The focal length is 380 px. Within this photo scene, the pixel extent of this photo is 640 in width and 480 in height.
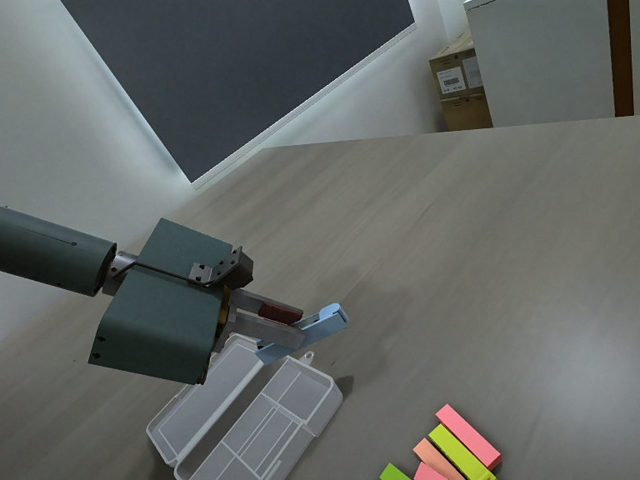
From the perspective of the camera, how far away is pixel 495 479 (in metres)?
0.25

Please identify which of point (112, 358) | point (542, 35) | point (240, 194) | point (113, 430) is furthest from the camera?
point (542, 35)

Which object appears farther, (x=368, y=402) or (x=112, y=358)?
(x=368, y=402)

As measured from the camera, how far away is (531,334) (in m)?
0.32

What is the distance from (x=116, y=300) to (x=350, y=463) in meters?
0.22

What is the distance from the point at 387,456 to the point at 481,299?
17.0 cm

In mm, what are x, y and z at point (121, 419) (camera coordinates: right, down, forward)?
(-248, 223, 473)

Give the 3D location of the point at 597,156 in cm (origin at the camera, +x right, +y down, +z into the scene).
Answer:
(33.5, -10.2, 46.5)

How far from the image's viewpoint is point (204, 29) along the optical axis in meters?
1.08

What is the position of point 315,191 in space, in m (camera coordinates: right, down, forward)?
(-0.010, -0.099, 0.771)

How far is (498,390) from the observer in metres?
0.30

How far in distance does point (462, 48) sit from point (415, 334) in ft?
4.61

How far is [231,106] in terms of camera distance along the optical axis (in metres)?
1.16

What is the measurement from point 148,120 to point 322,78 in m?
0.62

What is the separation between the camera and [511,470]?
25.2 cm

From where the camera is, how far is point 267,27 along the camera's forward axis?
3.903ft

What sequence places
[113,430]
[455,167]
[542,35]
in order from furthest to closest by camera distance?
[542,35] > [455,167] > [113,430]

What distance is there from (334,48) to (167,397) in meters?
1.27

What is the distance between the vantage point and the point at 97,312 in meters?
0.78

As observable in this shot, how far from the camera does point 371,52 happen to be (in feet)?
4.79

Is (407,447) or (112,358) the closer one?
(112,358)

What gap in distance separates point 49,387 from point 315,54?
3.925 ft

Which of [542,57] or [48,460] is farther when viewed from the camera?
[542,57]
